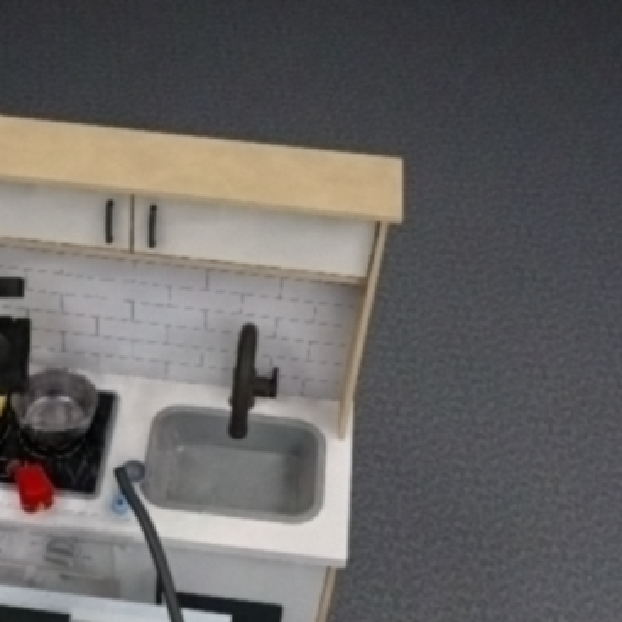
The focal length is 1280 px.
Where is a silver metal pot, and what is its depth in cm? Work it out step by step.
Pixel: (44, 409)
Edge pixels: (28, 437), (81, 373)
Size in pixels = √((81 - 28)² + (437 - 373)²) = 83 px
Real size ≈ 11.9 cm
Distance = focal length × real size / size in pixels = 1280 × 11.9 / 83 = 183.5 cm
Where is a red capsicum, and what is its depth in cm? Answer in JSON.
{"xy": [36, 487], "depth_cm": 164.8}
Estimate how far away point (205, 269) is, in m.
1.694
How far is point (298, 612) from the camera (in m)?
1.752
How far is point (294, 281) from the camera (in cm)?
168.8
